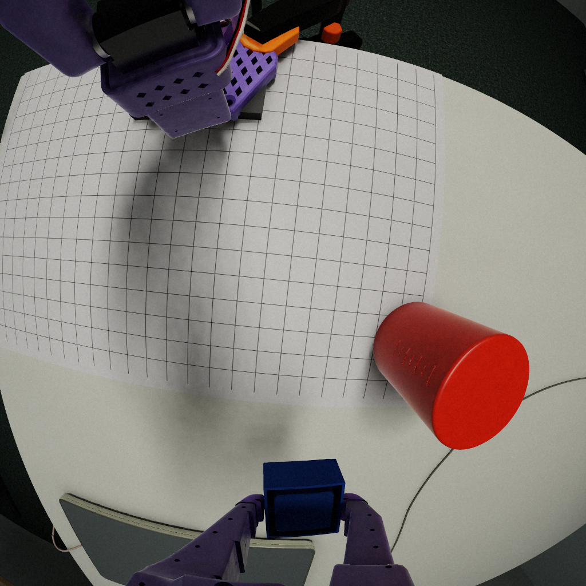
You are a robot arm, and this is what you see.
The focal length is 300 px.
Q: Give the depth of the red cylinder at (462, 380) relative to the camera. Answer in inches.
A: 4.7 in.
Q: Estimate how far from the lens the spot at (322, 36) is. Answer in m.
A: 0.176 m.
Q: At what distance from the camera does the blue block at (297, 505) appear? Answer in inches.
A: 3.7 in.
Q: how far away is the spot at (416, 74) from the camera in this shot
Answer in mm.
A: 185 mm.
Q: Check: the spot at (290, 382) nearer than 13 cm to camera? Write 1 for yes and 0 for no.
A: 0
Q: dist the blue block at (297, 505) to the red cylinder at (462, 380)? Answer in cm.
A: 9.1 cm.
